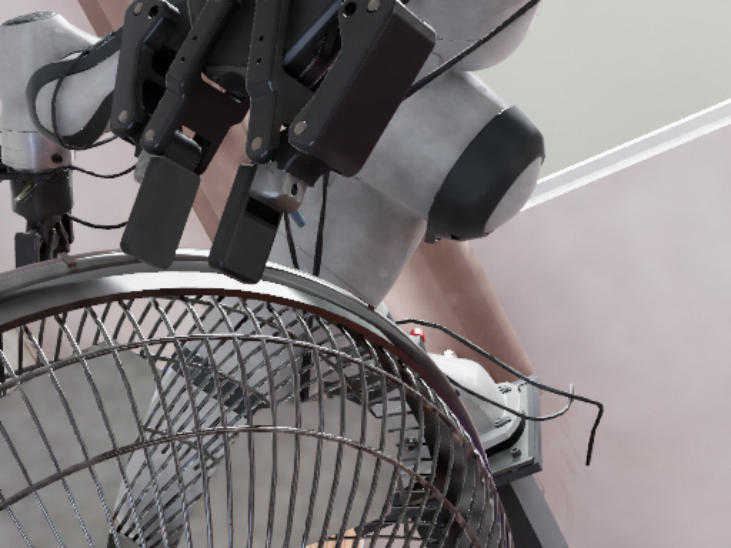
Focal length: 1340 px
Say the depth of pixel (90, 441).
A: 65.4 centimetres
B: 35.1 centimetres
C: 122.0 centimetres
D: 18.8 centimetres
A: 65.4 centimetres

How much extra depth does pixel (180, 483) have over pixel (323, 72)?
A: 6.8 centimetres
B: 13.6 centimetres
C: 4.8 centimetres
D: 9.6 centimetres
D: 9.6 centimetres

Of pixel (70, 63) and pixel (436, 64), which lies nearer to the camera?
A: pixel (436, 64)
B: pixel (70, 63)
A: pixel (436, 64)

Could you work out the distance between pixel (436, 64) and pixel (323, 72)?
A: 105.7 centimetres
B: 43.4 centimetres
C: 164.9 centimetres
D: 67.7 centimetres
B: 43.4 centimetres

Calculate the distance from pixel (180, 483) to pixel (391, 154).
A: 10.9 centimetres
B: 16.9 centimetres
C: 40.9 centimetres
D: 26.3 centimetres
C: 40.9 centimetres

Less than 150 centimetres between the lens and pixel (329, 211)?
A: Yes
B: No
A: Yes

